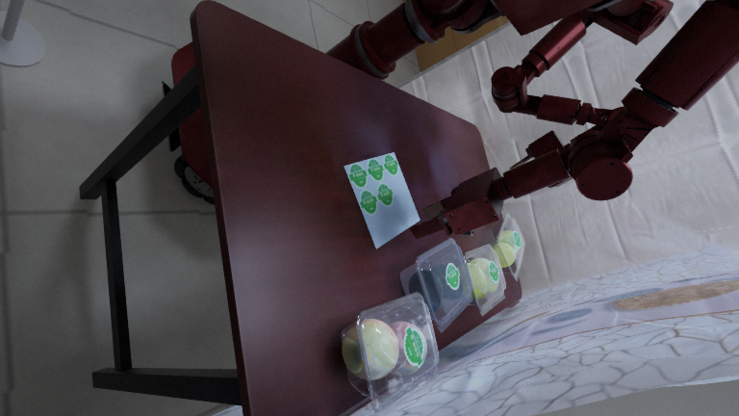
Operator: How far away does the green round label @ column 415, row 346 sit from the point where this was shot in centimetres? Number only.
Robot: 52.0
Operator: Which one is more in the foreground, the surface at column 596, row 126 or the surface at column 554, row 180?
Robot: surface at column 554, row 180
Operator: How far off is the green round label @ column 415, row 346 from the surface at column 215, row 78 in centimetres? Number only.
Robot: 45.9
Operator: How far is the surface at column 554, row 180 located from the surface at column 455, row 173 in centimetres? Number only.
Robot: 47.9
Operator: Depth estimate for the surface at column 592, row 180, please. [centimetres] Number only.
Robot: 45.0
Operator: If I'm looking through this camera, how far away is the surface at column 455, row 173 in centimetres? Number only.
Robot: 101.0
Operator: Work out how far the surface at column 303, row 241 is from the camera's viewpoint. [centimetres] Number only.
Robot: 52.2
